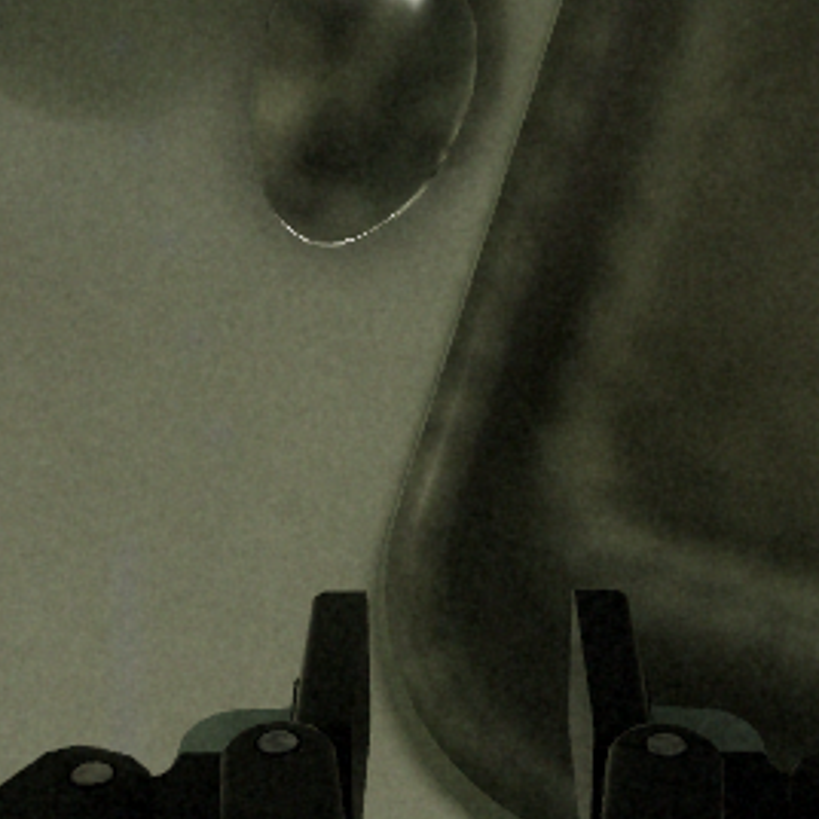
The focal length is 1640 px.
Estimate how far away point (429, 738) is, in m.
0.322
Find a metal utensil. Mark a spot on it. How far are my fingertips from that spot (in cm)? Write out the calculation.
Where the fingertips would meet: pixel (468, 657), depth ≈ 21.7 cm
Metal utensil: pixel (319, 129), depth ≈ 27.8 cm
Forward = object depth − fingertip depth = 27.8 − 21.7 = 6.1 cm
Right of the fingertips ≈ -2.5 cm
Down from the fingertips ≈ -8.3 cm
Distance = √(forward² + right² + down²) = √(6.1² + (-2.5)² + (-8.3)²) = 10.6 cm
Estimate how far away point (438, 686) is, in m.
0.325
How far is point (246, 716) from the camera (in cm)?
18.7
